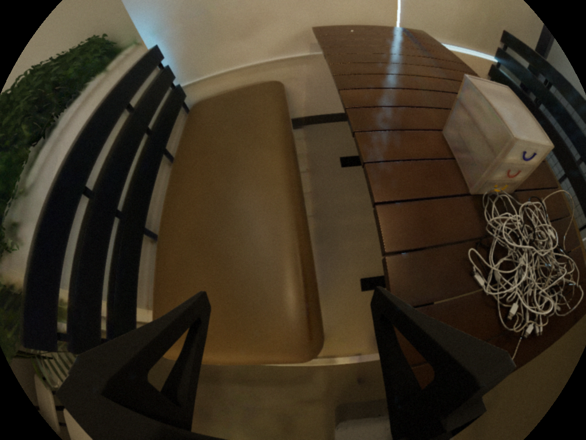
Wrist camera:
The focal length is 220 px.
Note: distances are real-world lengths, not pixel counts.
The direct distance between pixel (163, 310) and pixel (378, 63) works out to 110 cm.
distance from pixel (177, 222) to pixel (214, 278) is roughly 30 cm
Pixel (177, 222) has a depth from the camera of 79 cm.
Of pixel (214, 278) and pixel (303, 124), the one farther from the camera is pixel (303, 124).
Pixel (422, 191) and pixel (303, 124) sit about 133 cm from each other.
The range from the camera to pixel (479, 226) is 29 cm.
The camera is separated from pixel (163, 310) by 65 cm.
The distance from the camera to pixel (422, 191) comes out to 33 cm.
